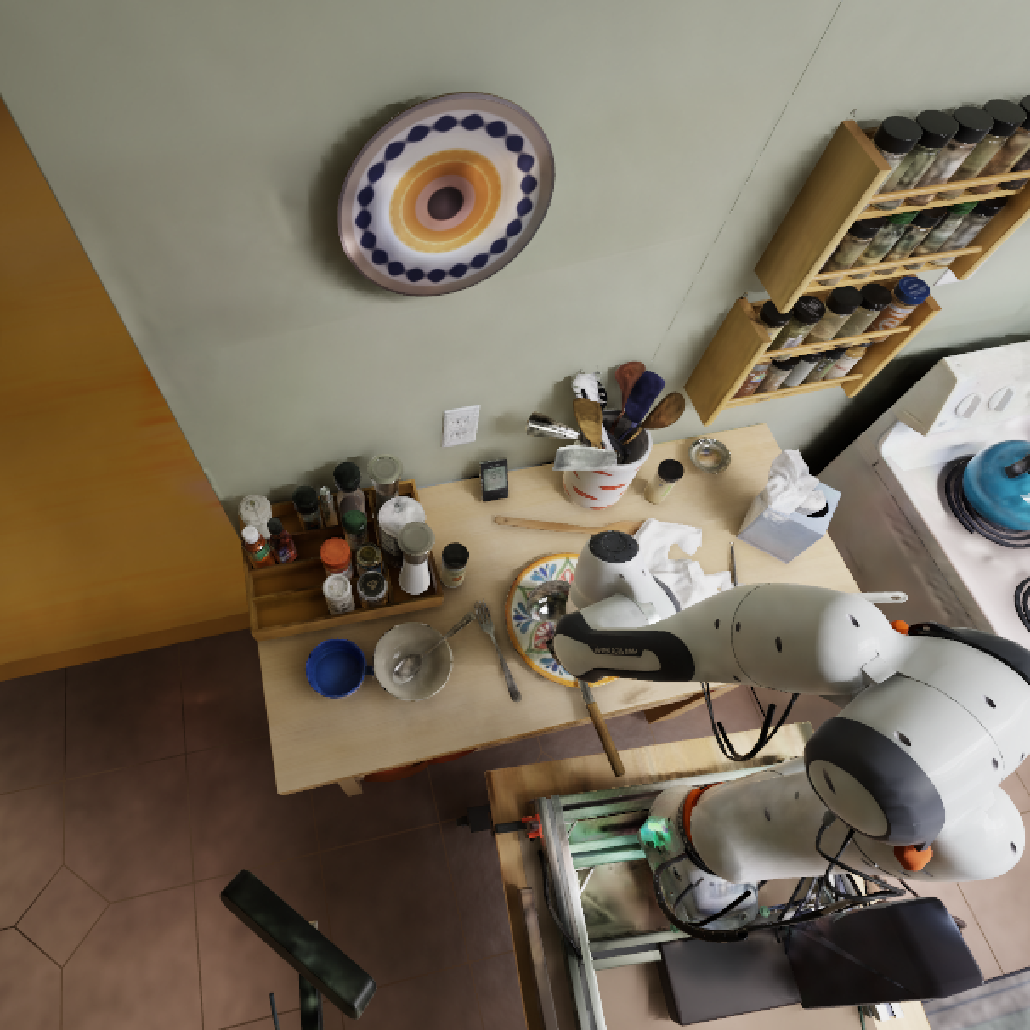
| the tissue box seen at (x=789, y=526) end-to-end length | 0.2 m. |
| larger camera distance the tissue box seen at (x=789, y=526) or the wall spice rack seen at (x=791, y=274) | The tissue box. |
